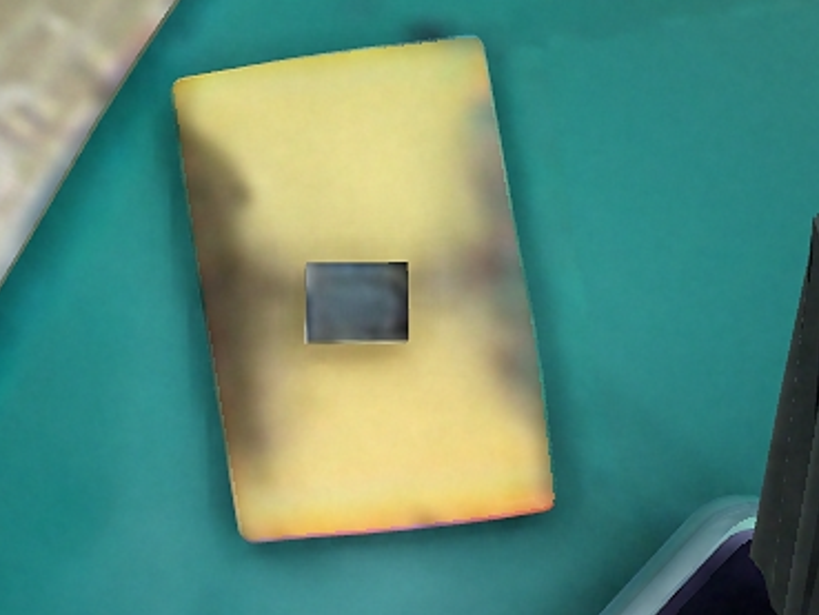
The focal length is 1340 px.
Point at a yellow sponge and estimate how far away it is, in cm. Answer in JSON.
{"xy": [336, 138], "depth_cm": 17.7}
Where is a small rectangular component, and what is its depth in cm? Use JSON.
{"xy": [376, 316], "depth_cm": 17.1}
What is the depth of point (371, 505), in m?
0.17
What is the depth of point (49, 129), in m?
0.18
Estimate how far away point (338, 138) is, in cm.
17.7
